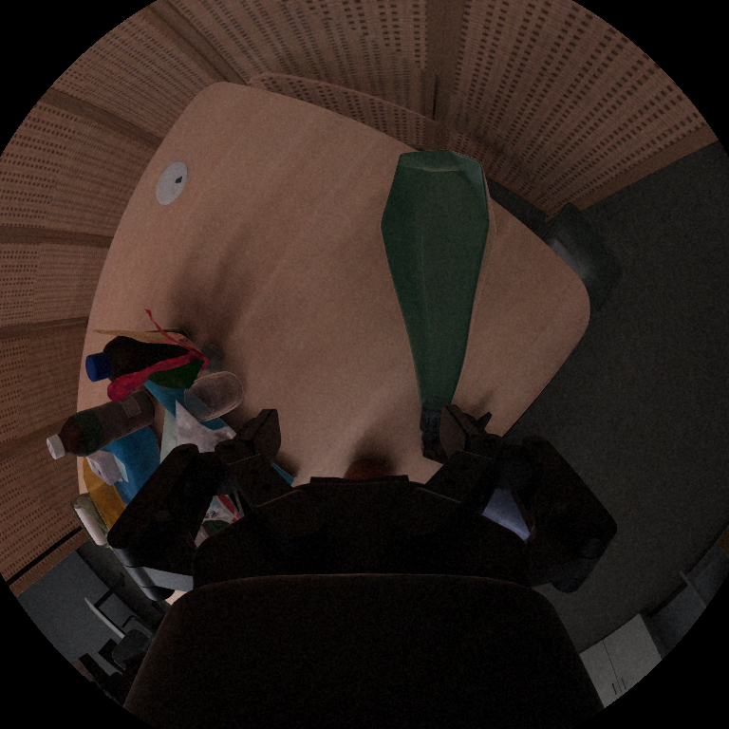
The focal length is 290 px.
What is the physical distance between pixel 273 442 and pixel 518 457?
11.1cm

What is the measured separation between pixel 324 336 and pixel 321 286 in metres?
0.06

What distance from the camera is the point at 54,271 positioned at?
2.167 feet

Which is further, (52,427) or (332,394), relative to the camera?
(52,427)

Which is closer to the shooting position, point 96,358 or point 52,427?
point 96,358

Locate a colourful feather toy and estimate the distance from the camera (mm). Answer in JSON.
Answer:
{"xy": [202, 359], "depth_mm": 328}

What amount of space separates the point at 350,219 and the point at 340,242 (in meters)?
0.03

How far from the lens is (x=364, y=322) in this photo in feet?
1.04

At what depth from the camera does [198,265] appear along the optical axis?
0.34 m

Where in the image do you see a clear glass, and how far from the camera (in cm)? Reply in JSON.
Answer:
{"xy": [205, 402], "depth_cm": 33.5}

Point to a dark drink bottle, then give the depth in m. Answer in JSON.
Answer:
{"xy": [74, 433], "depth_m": 0.238}

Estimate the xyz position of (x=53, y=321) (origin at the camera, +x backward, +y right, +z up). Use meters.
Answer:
(-0.797, -1.496, 0.208)

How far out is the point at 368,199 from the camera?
0.29 m

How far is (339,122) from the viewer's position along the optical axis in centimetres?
27.3

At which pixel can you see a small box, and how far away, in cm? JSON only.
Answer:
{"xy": [105, 460], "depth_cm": 31.8}

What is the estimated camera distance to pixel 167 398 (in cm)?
33.6

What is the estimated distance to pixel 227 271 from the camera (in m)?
0.33

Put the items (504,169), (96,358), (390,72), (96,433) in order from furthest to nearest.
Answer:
(504,169) > (390,72) > (96,433) > (96,358)

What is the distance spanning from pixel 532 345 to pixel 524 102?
574 millimetres

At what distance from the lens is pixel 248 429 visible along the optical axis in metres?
0.12

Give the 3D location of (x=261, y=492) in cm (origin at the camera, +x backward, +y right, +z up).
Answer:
(-6.8, -2.7, -3.4)
